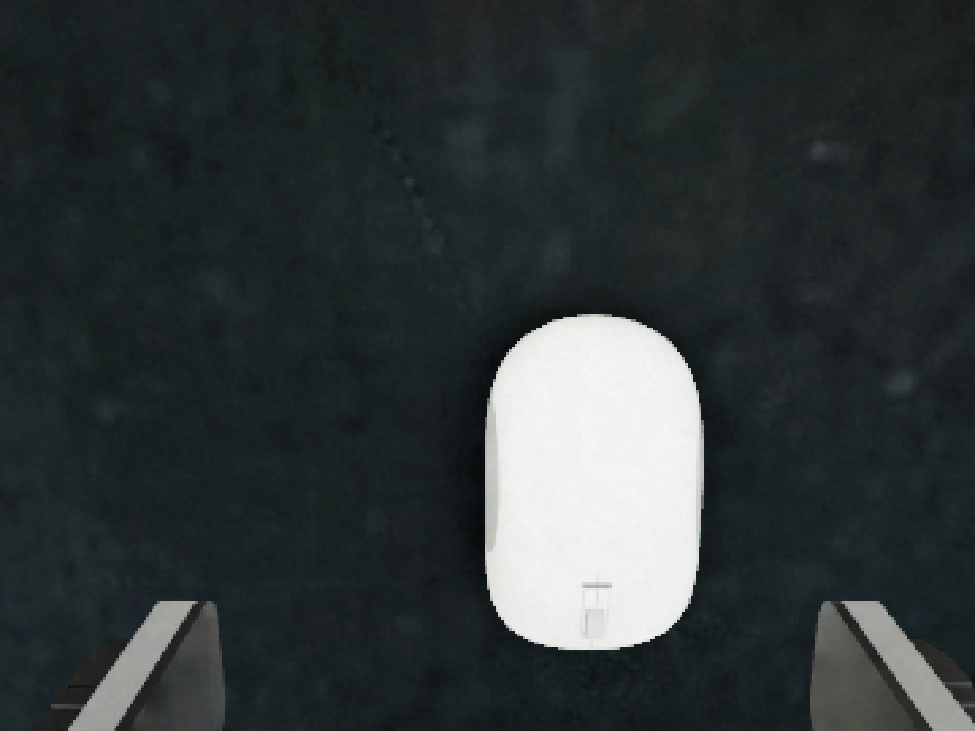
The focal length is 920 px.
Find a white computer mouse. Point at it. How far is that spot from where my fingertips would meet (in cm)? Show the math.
Where the fingertips would meet: pixel (517, 636), depth ≈ 13.8 cm
White computer mouse: pixel (589, 458), depth ≈ 23.6 cm
Forward = object depth - fingertip depth = 23.6 - 13.8 = 9.8 cm
Right of the fingertips ≈ 2.0 cm
Down from the fingertips ≈ -1.8 cm
Straight-line distance = √(forward² + right² + down²) = √(9.8² + 2.0² + (-1.8)²) = 10.2 cm
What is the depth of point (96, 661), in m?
0.119
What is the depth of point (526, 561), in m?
0.245
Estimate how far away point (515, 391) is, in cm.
24.3
